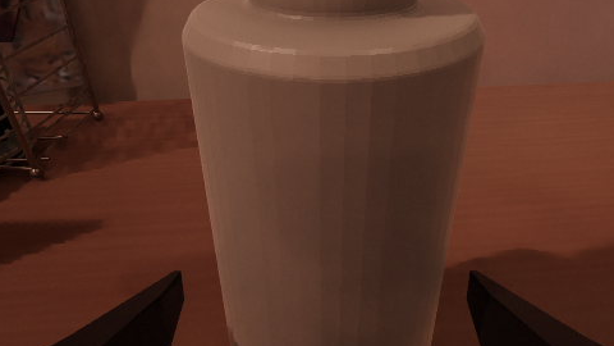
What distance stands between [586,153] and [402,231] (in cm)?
28.6

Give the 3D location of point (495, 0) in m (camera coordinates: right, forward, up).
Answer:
(0.167, 0.364, 0.152)

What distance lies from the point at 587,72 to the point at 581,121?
10.0 cm

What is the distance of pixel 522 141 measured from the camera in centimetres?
31.8

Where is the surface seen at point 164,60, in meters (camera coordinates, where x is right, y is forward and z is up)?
(-0.127, 0.379, 0.100)

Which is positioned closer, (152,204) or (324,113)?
(324,113)

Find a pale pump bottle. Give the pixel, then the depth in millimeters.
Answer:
(369, 167), 76 millimeters

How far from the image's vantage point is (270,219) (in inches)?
3.37

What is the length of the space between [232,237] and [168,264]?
0.142 m

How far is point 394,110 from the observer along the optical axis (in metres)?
0.071

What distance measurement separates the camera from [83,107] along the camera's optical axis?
15.20 inches

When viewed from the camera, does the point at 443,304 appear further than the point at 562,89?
No

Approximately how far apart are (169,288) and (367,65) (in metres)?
0.086

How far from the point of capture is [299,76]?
0.067 m

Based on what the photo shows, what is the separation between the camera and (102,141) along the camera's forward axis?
333mm

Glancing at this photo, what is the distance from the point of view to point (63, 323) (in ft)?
0.646

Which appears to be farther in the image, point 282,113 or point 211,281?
point 211,281

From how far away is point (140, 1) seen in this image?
13.77 inches
